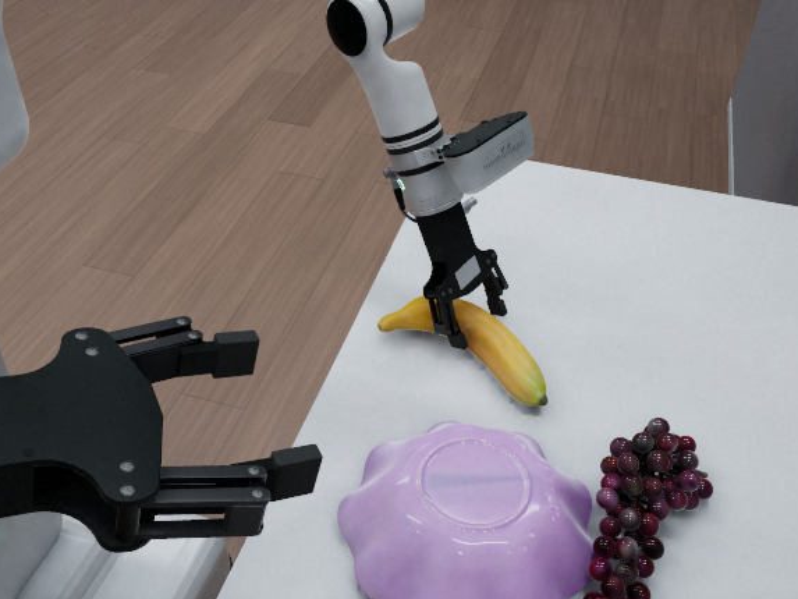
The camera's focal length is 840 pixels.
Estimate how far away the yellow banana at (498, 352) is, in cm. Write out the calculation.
True size ≈ 4.4 cm
Edges: (484, 366), (515, 337)
Size in the image = √((515 - 484)² + (366 - 337)²) = 42 px
Distance = focal length × true size / size in the image = 840 × 4.4 / 42 = 88.0 cm
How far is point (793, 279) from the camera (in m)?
1.000
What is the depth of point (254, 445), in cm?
173.1
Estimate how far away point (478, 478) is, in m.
0.690
